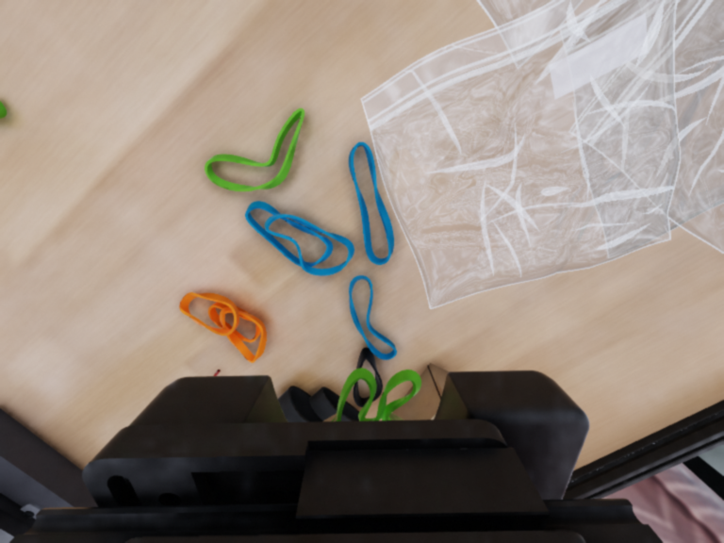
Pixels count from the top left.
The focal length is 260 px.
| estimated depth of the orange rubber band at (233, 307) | 19cm |
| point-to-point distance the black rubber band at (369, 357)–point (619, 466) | 29cm |
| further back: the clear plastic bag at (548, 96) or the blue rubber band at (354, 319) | the blue rubber band |
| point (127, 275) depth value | 19cm |
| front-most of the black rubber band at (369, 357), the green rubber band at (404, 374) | the green rubber band |
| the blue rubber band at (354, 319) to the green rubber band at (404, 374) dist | 8cm |
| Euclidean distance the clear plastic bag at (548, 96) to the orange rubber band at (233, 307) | 23cm |
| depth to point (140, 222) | 18cm |
